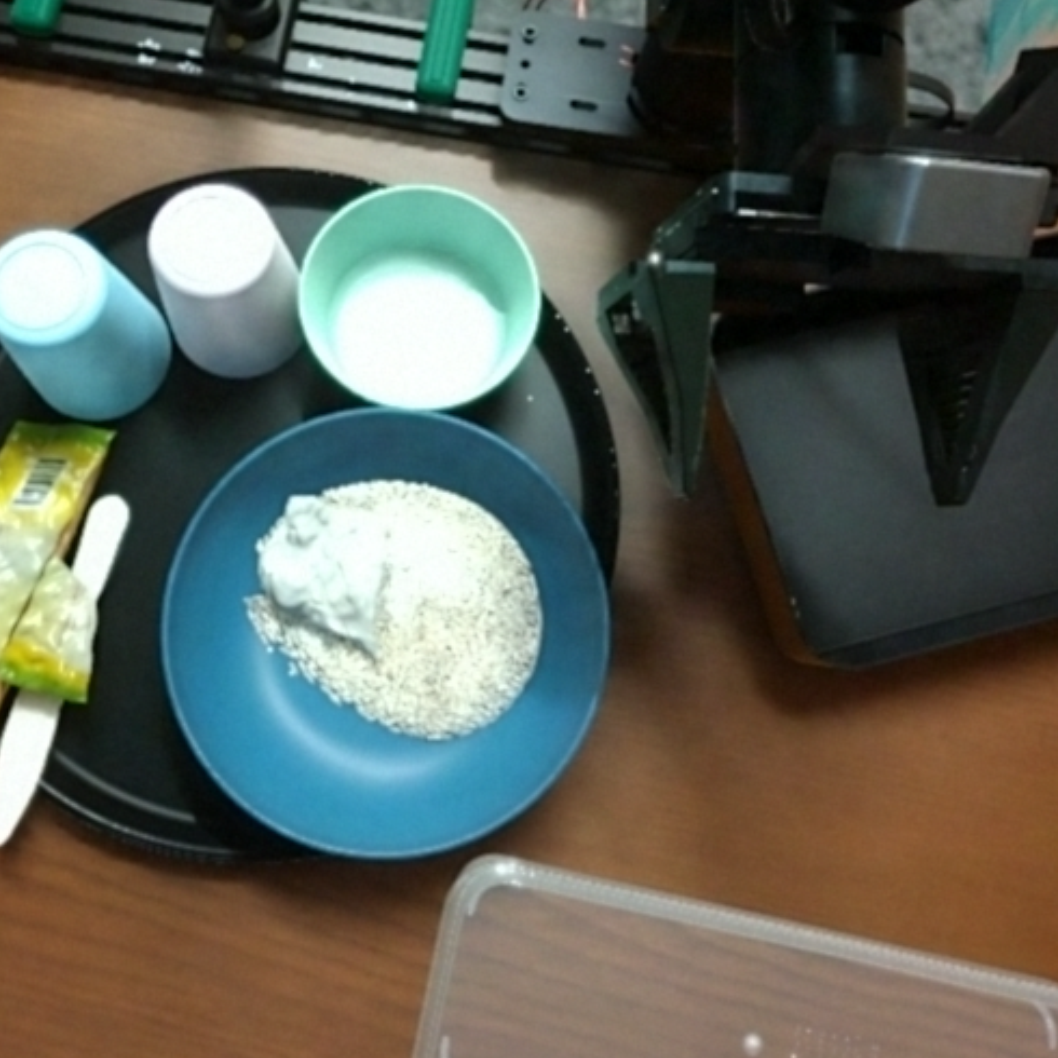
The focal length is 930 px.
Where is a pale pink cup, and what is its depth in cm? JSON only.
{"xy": [245, 268], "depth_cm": 42.0}
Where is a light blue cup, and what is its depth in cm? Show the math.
Position in the image: (42, 322)
Opposite edges: (25, 373), (121, 276)
Apparent size = √((121 - 25)² + (373 - 276)²) = 136 px
True size ≈ 6.5 cm
Distance = focal length × true size / apparent size = 930 × 6.5 / 136 = 44.4 cm
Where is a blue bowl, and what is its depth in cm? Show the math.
Position in the image: (357, 797)
Opposite edges: (385, 408), (385, 858)
Apparent size = 858 - 408 = 450 px
True size ≈ 20.5 cm
Distance = focal length × true size / apparent size = 930 × 20.5 / 450 = 42.4 cm
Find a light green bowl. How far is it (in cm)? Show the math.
Position in the image: (437, 320)
Opposite edges: (336, 215), (500, 379)
Apparent size = √((500 - 336)² + (379 - 215)²) = 232 px
True size ≈ 11.8 cm
Distance = focal length × true size / apparent size = 930 × 11.8 / 232 = 47.3 cm
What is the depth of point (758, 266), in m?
0.325
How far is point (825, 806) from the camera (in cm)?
45.9
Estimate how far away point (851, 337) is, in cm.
51.3
